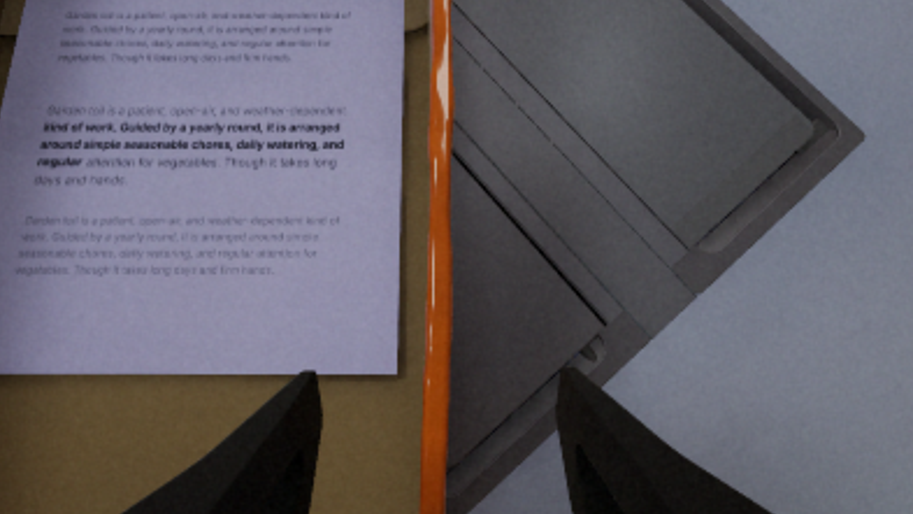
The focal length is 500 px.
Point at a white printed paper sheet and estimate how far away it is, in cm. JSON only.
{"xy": [228, 33], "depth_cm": 27.1}
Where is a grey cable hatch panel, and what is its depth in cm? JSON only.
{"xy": [635, 282], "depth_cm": 26.0}
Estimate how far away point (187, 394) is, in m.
0.232
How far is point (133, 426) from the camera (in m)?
0.230
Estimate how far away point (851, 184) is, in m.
0.276
